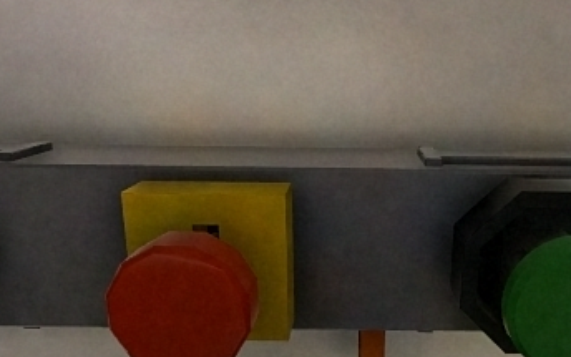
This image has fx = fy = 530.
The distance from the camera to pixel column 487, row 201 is 13.1 centimeters.
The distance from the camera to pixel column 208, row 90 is 17.7 centimeters.
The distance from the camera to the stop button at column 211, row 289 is 10.9 centimeters.
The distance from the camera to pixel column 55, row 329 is 20.4 centimeters.
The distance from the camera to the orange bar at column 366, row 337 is 15.4 centimeters.
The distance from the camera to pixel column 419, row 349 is 18.7 centimeters.
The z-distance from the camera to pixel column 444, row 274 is 14.1 centimeters.
